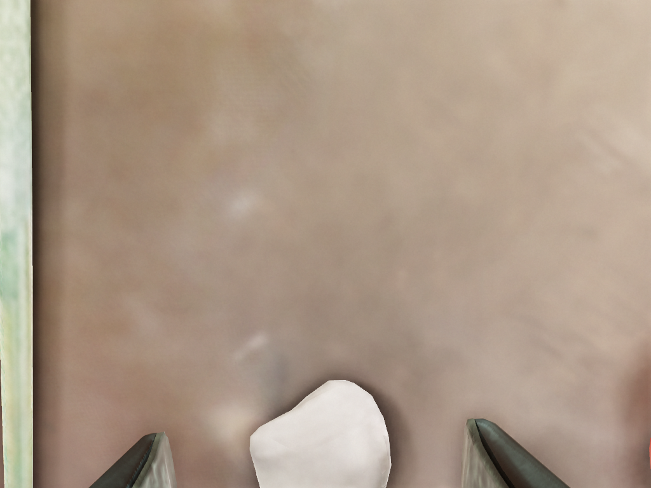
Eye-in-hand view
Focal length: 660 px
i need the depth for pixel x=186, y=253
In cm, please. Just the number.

10.7

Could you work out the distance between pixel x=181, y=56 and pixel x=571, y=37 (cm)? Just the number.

5.6

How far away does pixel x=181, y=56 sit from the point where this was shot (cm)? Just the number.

9.8

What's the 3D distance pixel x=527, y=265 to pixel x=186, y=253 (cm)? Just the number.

5.4

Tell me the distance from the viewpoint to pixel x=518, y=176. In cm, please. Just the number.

9.9

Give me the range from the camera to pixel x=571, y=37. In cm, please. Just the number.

9.3

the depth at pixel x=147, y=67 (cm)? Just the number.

9.9

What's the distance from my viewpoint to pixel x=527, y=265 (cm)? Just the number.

10.2

